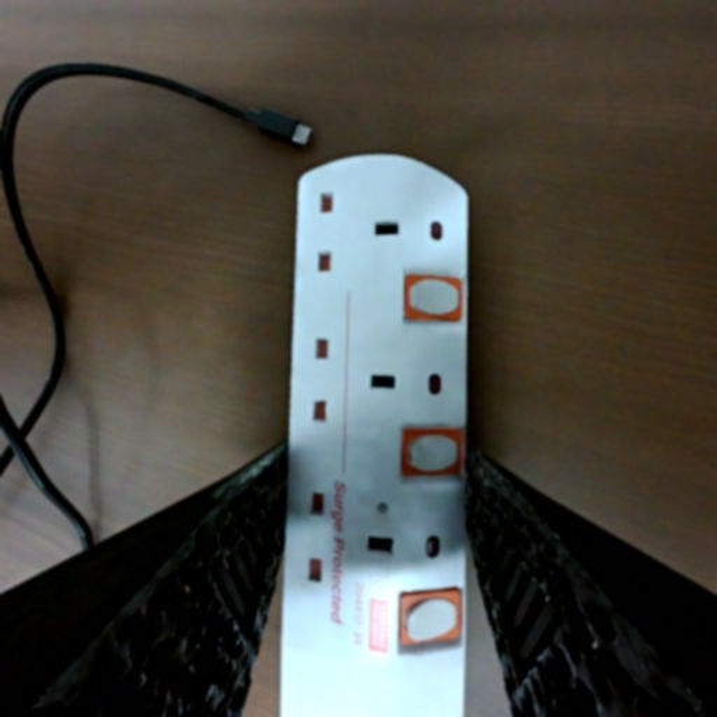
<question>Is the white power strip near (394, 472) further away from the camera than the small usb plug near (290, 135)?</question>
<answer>nope</answer>
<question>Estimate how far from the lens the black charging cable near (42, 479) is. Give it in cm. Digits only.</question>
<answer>10.0</answer>
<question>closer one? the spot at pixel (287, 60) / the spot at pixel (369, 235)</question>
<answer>spot at pixel (369, 235)</answer>
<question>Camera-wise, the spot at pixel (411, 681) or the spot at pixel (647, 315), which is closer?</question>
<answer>spot at pixel (411, 681)</answer>
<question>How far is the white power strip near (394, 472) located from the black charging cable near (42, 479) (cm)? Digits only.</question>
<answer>15.9</answer>
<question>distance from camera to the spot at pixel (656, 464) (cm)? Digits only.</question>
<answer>8.9</answer>
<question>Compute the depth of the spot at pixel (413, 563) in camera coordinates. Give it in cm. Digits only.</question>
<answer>7.3</answer>
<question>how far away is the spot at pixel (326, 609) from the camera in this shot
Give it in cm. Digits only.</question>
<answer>7.5</answer>
